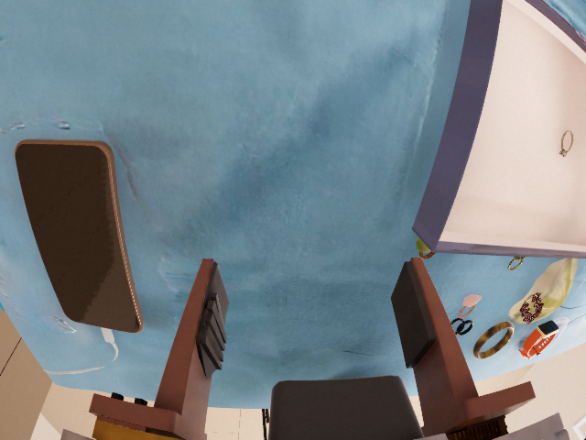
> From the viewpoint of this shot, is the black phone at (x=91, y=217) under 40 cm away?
Yes
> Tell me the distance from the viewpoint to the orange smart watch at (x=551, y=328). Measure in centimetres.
31.2 cm
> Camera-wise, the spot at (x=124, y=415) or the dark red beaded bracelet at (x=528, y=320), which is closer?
The spot at (x=124, y=415)
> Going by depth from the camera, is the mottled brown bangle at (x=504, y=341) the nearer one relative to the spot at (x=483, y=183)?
No
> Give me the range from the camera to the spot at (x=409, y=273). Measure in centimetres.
10.9 cm
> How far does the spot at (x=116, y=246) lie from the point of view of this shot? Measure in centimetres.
17.8 cm
